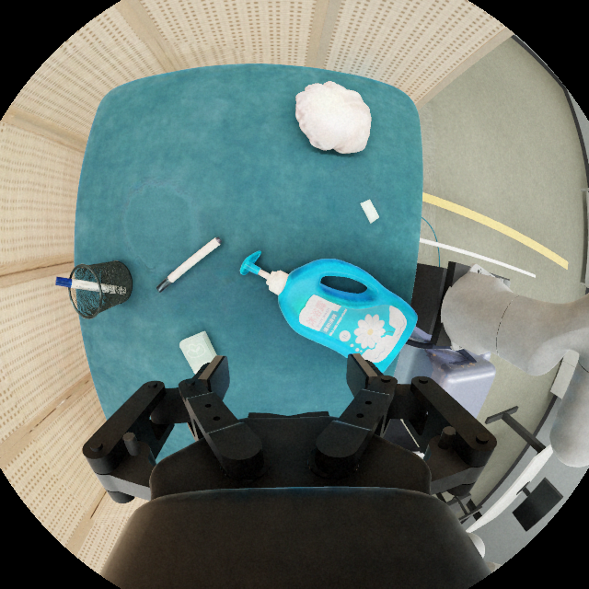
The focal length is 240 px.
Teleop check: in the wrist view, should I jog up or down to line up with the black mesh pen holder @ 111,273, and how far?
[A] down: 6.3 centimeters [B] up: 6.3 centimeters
B
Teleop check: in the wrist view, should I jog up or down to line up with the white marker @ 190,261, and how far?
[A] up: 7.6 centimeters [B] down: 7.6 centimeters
A
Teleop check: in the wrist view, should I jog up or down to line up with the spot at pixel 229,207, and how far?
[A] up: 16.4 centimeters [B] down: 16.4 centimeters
A
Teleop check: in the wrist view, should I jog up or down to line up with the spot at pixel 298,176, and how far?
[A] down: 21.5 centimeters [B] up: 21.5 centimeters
B
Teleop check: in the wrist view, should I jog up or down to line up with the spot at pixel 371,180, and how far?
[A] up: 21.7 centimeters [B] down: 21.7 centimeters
A
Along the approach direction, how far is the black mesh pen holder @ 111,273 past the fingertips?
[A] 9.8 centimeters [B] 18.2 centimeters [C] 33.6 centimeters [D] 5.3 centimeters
B
